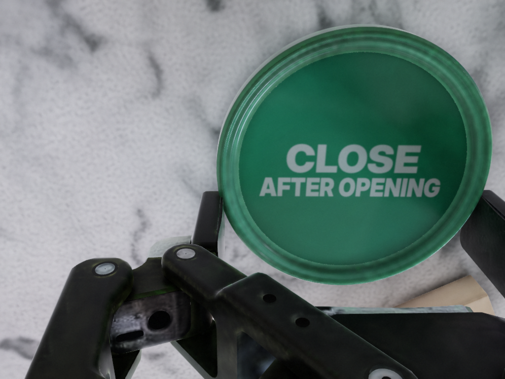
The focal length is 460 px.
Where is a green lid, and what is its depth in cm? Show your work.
Location: (376, 124)
Endpoints: (216, 154), (492, 154)
Size in the image = 492 - 216 = 276 px
True size ≈ 8.5 cm
Distance from the camera = focal length × true size / size in the image = 460 × 8.5 / 276 = 14.2 cm
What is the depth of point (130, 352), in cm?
11.3
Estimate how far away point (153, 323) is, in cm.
11.0
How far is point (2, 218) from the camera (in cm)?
18.5
